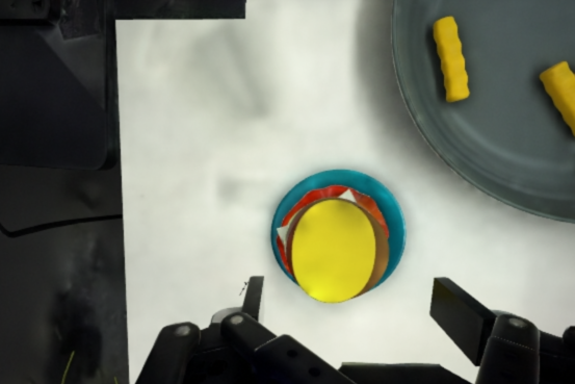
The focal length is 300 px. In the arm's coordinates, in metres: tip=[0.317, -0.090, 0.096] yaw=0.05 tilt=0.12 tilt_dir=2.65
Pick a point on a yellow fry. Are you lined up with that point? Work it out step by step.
Yellow fry: at (574, 98)
Where the gripper would land: (337, 265)
Offset right in the picture ≈ 0.143 m
Offset up in the picture ≈ 0.105 m
Picture right, in the arm's axes = (cos(yaw), sin(yaw)) = (cos(0.05), sin(0.05)) = (0.999, 0.050)
Picture up, in the arm's axes = (-sin(yaw), cos(yaw)) = (-0.050, 0.999)
Move = offset right × picture right + offset up × picture up = 0.143 × (0.999, 0.050) + 0.105 × (-0.050, 0.999) = (0.138, 0.112) m
New position = tip + move = (0.317, -0.090) + (0.138, 0.112) = (0.455, 0.022) m
Length of the move = √(0.138² + 0.112²) = 0.178 m
Lined up (within 0.02 m)? 0.178 ≥ 0.02, so no
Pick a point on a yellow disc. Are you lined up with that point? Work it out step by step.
Yellow disc: at (336, 277)
Where the gripper would land: (337, 265)
Offset right in the picture ≈ 0.000 m
Offset up in the picture ≈ -0.008 m
Picture right, in the arm's axes = (cos(yaw), sin(yaw)) = (cos(0.05), sin(0.05)) = (0.999, 0.050)
Picture up, in the arm's axes = (-sin(yaw), cos(yaw)) = (-0.050, 0.999)
Move = offset right × picture right + offset up × picture up = 0.000 × (0.999, 0.050) + (-0.008) × (-0.050, 0.999) = (0.000, -0.008) m
New position = tip + move = (0.317, -0.090) + (0.000, -0.008) = (0.317, -0.098) m
Length of the move = √(0.000² + (-0.008)²) = 0.008 m
Lined up (within 0.02 m)? 0.008 < 0.02, so yes
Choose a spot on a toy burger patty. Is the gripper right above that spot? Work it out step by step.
Toy burger patty: at (380, 245)
Where the gripper would land: (337, 265)
Offset right in the picture ≈ 0.027 m
Offset up in the picture ≈ 0.014 m
Picture right, in the arm's axes = (cos(yaw), sin(yaw)) = (cos(0.05), sin(0.05)) = (0.999, 0.050)
Picture up, in the arm's axes = (-sin(yaw), cos(yaw)) = (-0.050, 0.999)
Move = offset right × picture right + offset up × picture up = 0.027 × (0.999, 0.050) + 0.014 × (-0.050, 0.999) = (0.026, 0.015) m
New position = tip + move = (0.317, -0.090) + (0.026, 0.015) = (0.343, -0.075) m
Length of the move = √(0.026² + 0.015²) = 0.030 m
Lined up (within 0.02 m)? 0.030 ≥ 0.02, so no
